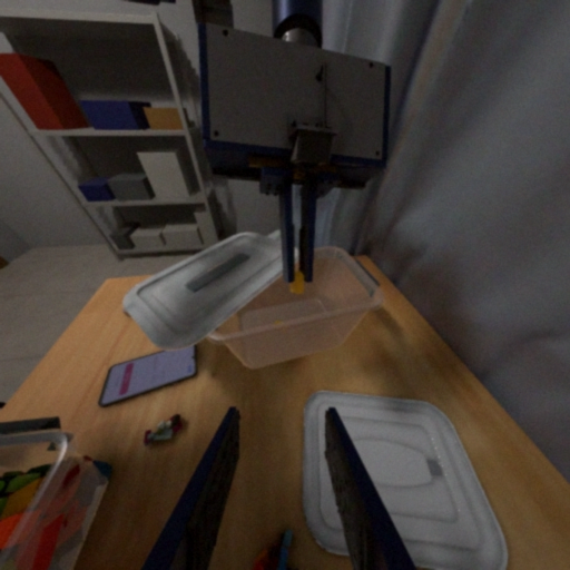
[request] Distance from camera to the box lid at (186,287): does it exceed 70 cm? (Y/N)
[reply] N
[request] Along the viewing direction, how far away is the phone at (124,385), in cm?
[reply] 35.3 cm
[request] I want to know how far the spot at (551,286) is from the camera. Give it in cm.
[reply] 25.0 cm
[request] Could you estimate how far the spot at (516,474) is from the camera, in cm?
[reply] 27.7 cm
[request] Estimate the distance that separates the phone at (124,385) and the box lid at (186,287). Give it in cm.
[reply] 23.2 cm
